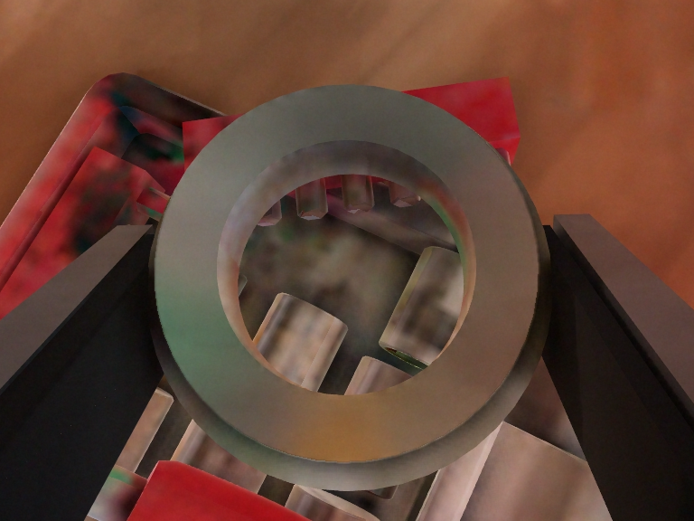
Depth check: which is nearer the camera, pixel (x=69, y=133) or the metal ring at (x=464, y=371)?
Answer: The metal ring at (x=464, y=371)
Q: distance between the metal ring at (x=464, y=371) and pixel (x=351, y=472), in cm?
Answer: 1.6 cm
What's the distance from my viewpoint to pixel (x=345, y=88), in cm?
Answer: 6.5 cm
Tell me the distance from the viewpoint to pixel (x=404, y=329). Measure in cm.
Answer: 13.3 cm
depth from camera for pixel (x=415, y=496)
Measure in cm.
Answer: 13.9 cm
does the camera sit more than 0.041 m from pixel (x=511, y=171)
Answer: Yes
